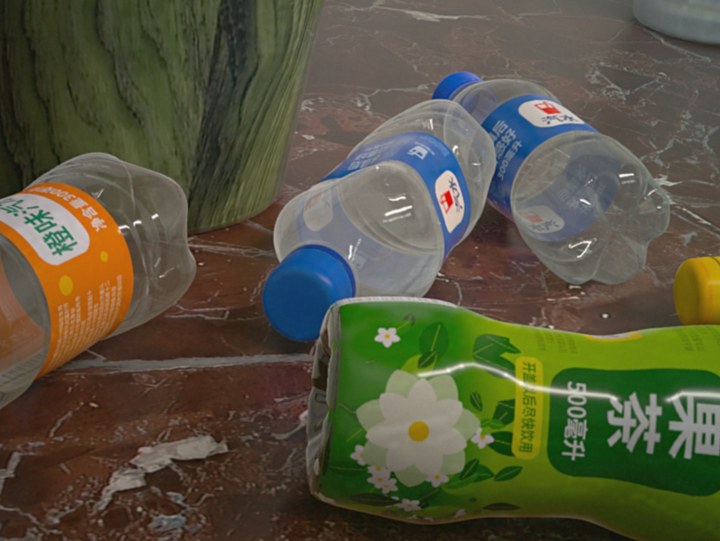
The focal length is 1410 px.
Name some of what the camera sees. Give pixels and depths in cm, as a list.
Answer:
- green plastic bottle (395, 395): 39.4 cm
- clear plastic bottle (583, 204): 57.6 cm

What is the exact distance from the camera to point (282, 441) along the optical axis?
1.513 ft

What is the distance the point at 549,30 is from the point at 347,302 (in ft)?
2.00

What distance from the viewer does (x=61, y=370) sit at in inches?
18.81

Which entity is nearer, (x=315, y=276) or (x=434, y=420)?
(x=434, y=420)

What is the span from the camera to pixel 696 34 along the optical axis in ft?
3.34

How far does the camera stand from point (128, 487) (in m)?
0.42

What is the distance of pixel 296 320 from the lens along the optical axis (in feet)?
1.66

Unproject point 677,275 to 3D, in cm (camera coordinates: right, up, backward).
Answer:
(12.9, -0.2, -57.5)

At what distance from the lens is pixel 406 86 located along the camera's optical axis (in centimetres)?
81.9

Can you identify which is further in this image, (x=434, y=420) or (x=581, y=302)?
(x=581, y=302)

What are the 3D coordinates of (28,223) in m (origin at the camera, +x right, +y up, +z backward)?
(-0.103, 0.015, -0.439)

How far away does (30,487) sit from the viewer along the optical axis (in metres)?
0.42

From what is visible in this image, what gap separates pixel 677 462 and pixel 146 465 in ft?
0.53

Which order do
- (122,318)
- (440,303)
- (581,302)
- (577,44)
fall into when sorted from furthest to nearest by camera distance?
(577,44)
(581,302)
(122,318)
(440,303)

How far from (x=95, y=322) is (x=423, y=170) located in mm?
156

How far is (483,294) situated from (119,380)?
0.569 feet

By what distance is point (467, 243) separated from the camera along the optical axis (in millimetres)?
630
